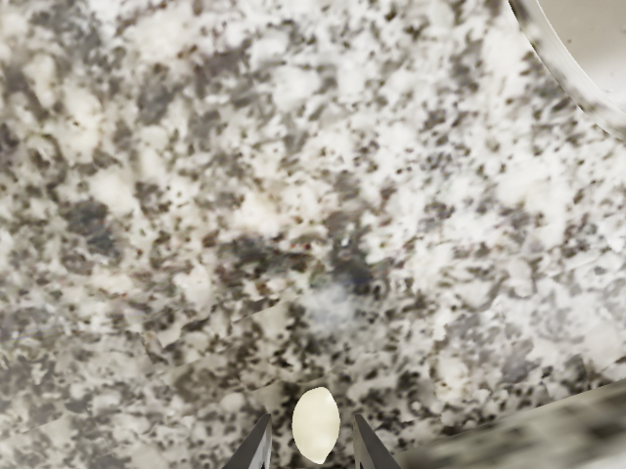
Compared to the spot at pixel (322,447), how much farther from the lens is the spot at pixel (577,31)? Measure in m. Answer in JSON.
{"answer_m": 0.107}
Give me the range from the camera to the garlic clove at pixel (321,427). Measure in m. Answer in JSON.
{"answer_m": 0.091}
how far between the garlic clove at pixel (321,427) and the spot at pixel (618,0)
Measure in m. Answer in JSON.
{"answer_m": 0.370}
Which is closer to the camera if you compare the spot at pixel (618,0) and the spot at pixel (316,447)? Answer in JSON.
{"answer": "spot at pixel (316,447)"}
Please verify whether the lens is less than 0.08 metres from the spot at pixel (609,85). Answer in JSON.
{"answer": false}
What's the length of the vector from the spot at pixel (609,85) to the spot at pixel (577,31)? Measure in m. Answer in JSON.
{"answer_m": 0.051}
